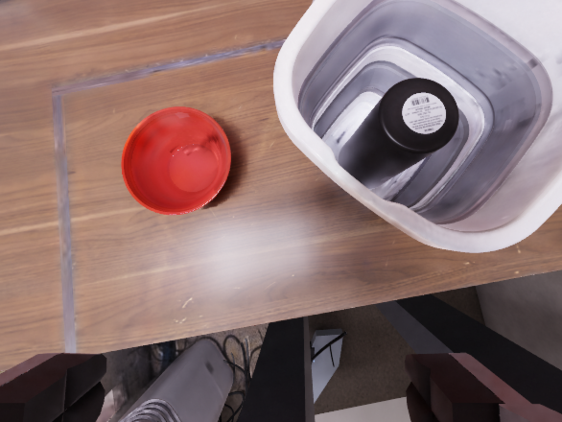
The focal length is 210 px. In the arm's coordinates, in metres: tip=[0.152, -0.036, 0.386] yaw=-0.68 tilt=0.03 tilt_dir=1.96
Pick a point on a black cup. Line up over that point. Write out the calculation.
Black cup: pixel (423, 128)
Where the gripper would land: (294, 244)
Error right in the image ≈ 0.118 m
Error up in the image ≈ 0.120 m
Image right, in the arm's axes = (cos(yaw), sin(yaw)) = (cos(-0.68), sin(-0.68)) = (0.778, -0.629)
Image up, in the arm's axes = (-sin(yaw), cos(yaw)) = (0.629, 0.778)
Move = error right × image right + error up × image up = 0.118 × (0.778, -0.629) + 0.120 × (0.629, 0.778) = (0.167, 0.019) m
Target = tip + move = (0.152, -0.036) + (0.167, 0.019) = (0.319, -0.017) m
Length of the move = √(0.167² + 0.019²) = 0.168 m
Lined up before moving (within 0.02 m)? 0.168 ≥ 0.02, so no
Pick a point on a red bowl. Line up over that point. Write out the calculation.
Red bowl: pixel (176, 144)
Where the gripper would land: (294, 244)
Error right in the image ≈ -0.198 m
Error up in the image ≈ 0.165 m
Image right, in the arm's axes = (cos(yaw), sin(yaw)) = (cos(-0.68), sin(-0.68)) = (0.778, -0.629)
Image up, in the arm's axes = (-sin(yaw), cos(yaw)) = (0.629, 0.778)
Move = error right × image right + error up × image up = -0.198 × (0.778, -0.629) + 0.165 × (0.629, 0.778) = (-0.050, 0.253) m
Target = tip + move = (0.152, -0.036) + (-0.050, 0.253) = (0.102, 0.217) m
Length of the move = √((-0.050)² + 0.253²) = 0.258 m
Lined up before moving (within 0.02 m)? 0.258 ≥ 0.02, so no
